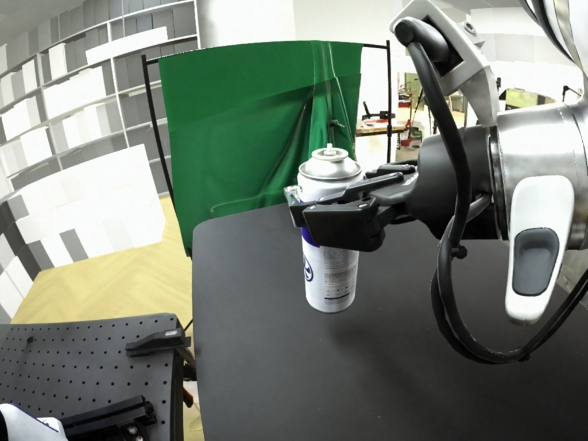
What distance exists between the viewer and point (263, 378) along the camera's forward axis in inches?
12.06

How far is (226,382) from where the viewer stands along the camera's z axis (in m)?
0.302

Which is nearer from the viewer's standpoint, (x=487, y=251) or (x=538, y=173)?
(x=538, y=173)

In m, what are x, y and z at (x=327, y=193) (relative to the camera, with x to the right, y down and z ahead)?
(0.027, -0.022, 0.215)

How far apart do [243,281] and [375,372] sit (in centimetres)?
28.8

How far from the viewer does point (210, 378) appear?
0.306 m

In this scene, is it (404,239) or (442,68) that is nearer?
(442,68)

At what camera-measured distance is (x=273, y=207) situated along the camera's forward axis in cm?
73.6

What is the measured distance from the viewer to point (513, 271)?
0.091 metres

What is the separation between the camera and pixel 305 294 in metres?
0.440

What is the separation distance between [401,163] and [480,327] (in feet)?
1.013

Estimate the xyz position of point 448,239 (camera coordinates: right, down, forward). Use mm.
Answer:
(56, 7, 84)

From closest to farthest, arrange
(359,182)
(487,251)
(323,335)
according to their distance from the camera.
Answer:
(359,182) < (323,335) < (487,251)

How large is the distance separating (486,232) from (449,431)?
26.5cm

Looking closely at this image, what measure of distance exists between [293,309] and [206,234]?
0.333 meters

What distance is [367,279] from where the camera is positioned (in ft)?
1.503

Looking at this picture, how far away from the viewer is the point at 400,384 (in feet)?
0.905

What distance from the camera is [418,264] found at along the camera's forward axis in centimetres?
47.5

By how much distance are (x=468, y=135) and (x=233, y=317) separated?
0.403 metres

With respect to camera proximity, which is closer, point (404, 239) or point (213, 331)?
point (213, 331)

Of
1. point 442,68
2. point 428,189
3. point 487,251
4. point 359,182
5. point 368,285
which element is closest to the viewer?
point 442,68

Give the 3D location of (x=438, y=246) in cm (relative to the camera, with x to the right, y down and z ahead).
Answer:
(5.4, 1.0, 8.8)

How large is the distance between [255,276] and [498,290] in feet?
1.542
